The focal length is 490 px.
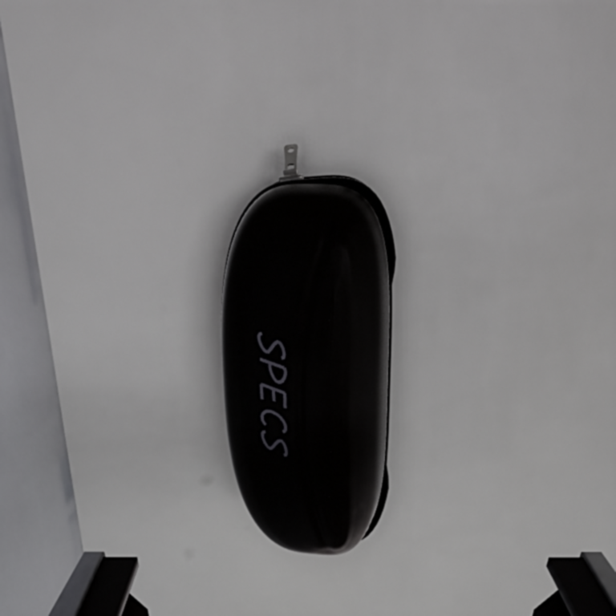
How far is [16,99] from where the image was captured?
0.727 feet

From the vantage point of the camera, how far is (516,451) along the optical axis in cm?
24.1

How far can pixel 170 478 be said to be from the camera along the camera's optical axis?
0.27 metres

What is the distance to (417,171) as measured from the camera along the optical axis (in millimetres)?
210

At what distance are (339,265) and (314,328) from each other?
0.03 metres

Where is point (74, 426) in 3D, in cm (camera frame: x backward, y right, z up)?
(-26.7, -12.7, -6.5)

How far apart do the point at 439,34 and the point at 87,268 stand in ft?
0.62

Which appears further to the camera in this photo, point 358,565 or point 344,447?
point 358,565

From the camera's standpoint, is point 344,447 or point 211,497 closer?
point 344,447

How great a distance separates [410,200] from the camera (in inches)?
8.42

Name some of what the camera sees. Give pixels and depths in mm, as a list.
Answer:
- black glasses case (338, 268): 170 mm

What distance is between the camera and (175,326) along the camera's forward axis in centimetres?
24.4

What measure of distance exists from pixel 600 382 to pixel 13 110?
0.978ft

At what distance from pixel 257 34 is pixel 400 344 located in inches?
5.86

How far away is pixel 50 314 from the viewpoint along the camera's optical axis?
0.820 ft

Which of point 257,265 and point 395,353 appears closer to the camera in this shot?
point 257,265

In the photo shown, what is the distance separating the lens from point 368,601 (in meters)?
0.28

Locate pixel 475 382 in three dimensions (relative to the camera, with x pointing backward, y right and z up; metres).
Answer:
(-0.234, 0.080, -0.036)
